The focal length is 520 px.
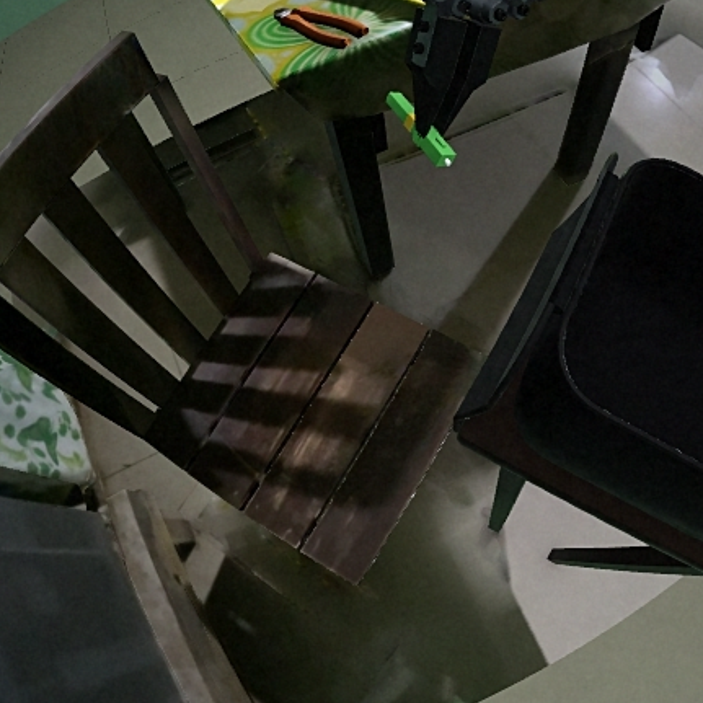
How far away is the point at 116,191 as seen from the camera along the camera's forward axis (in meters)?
1.353

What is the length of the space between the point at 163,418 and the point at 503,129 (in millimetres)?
1093

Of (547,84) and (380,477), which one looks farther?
(547,84)

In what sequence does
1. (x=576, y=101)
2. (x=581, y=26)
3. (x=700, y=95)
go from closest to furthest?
(x=581, y=26)
(x=576, y=101)
(x=700, y=95)

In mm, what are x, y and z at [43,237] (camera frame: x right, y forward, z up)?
(-922, 1339, 328)

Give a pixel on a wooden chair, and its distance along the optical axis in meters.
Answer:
[269,390], 0.704 meters

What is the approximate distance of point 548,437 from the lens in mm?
260

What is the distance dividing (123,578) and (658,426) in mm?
733

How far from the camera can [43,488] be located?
64.6 centimetres

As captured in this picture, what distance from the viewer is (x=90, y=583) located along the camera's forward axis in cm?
60.2

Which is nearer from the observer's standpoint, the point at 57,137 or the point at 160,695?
the point at 57,137

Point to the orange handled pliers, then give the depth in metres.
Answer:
(309, 15), 0.485 metres

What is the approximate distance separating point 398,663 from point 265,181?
1.145m

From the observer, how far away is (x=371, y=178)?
0.809 m

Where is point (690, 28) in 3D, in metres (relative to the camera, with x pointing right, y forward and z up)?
(1.240, 1.341, 1.147)

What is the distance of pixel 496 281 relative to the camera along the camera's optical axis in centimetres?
109.0

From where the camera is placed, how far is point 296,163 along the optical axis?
1287mm

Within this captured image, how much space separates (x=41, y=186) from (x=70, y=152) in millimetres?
41

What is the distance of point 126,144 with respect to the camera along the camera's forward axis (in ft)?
1.463
